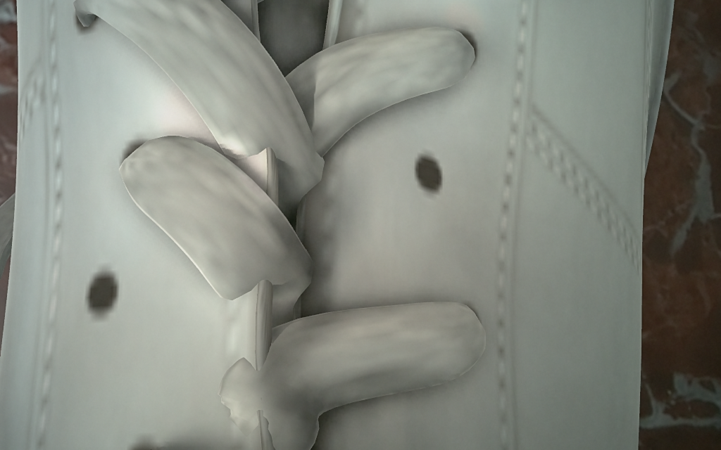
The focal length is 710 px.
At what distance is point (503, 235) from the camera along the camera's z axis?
7.1 centimetres

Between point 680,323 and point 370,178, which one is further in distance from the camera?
point 680,323

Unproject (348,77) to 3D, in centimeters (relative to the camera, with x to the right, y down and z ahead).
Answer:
(-0.1, -1.2, 5.8)

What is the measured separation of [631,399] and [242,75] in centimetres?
6.5

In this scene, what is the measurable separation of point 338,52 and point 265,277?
21 millimetres

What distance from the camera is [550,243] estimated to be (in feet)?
0.252

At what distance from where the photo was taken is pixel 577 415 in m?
0.075

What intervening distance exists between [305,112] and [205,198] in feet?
0.039

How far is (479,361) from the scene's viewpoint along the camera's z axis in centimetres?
6.4

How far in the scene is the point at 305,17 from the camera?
66mm

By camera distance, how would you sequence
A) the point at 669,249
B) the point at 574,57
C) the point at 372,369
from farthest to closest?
the point at 669,249, the point at 574,57, the point at 372,369

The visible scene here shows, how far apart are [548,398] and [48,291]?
4.8 centimetres

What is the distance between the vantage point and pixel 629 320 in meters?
0.090

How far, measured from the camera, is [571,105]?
82 millimetres

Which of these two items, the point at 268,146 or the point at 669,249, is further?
the point at 669,249

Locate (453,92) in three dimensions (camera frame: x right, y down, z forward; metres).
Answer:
(0.009, -0.013, 0.068)

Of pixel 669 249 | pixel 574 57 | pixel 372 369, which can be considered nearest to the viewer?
pixel 372 369

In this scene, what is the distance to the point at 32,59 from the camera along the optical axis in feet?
0.224

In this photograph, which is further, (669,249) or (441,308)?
(669,249)

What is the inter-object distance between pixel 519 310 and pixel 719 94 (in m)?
0.163

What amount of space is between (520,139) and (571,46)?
1.5 centimetres

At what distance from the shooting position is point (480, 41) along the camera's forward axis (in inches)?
2.80

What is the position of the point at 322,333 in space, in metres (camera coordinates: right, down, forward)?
(-0.003, 0.008, 0.051)
